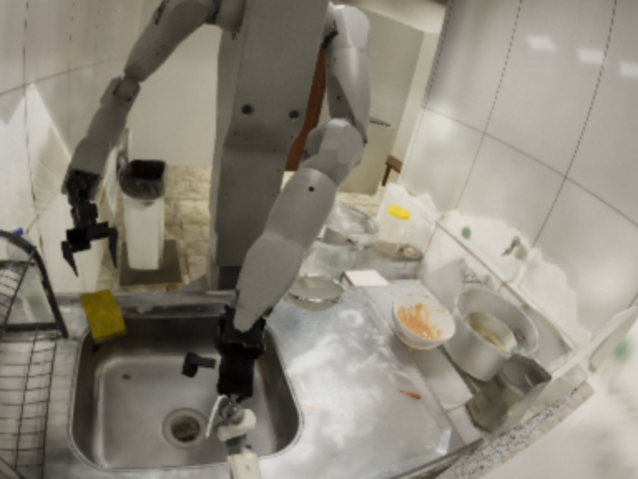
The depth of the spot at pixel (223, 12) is 67.5 cm.
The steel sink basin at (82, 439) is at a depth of 42.7 cm.
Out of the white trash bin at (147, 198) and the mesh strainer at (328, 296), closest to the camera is the mesh strainer.
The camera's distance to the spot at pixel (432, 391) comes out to 66.4 cm.
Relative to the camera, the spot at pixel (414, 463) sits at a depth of 51.2 cm.
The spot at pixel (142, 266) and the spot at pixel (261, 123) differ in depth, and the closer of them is the spot at pixel (261, 123).
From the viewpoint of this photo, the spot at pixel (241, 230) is 100.0 cm away.
